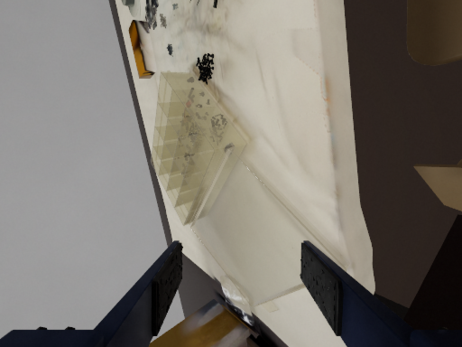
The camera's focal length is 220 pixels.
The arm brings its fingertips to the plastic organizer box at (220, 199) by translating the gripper 2.4 cm left, 0.9 cm up and 21.3 cm forward.
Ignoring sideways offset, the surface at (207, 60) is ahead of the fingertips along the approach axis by 20.1 cm.
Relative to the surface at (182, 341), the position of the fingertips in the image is higher.
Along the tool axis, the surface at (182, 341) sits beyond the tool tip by 27.4 cm.
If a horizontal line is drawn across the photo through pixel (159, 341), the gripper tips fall above it.
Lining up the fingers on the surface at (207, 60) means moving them 4.3 cm left and 23.1 cm up.
